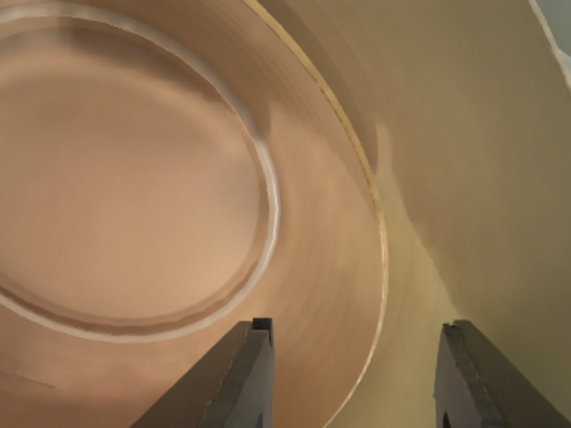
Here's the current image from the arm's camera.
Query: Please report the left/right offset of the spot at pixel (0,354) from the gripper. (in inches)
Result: It comes to 3.3 in to the left.
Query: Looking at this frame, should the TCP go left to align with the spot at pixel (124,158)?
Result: Yep.
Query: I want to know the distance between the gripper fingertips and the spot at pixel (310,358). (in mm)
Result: That's about 36 mm.
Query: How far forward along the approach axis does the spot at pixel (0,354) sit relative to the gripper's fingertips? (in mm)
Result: Close to 34 mm.
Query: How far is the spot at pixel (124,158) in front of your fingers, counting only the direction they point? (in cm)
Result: The spot at pixel (124,158): 4.6 cm.
